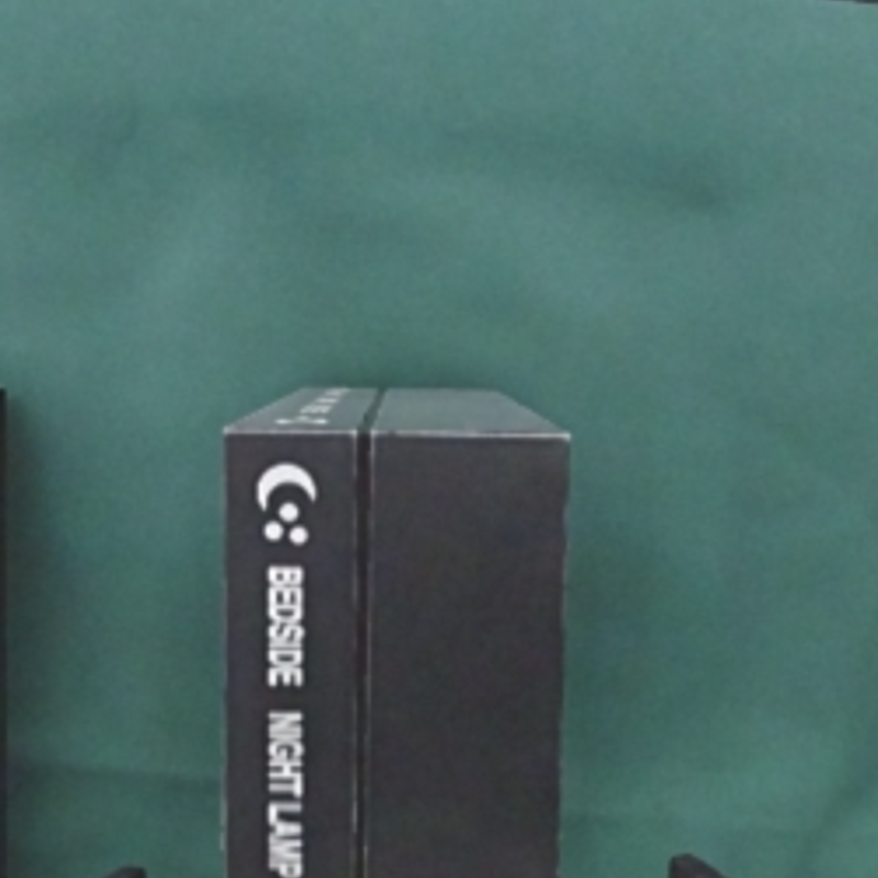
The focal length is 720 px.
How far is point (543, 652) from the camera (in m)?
0.110
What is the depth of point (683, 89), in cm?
19.6
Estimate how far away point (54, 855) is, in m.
0.200
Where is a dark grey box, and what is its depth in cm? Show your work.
Position in the image: (432, 526)
Edges: (356, 793), (558, 794)
Size in pixels = √((558 - 356)² + (794 - 793)²) = 202 px
Real size ≈ 3.1 cm
Depth = focal length · real size / size in pixels = 720 · 3.1 / 202 = 11.0 cm
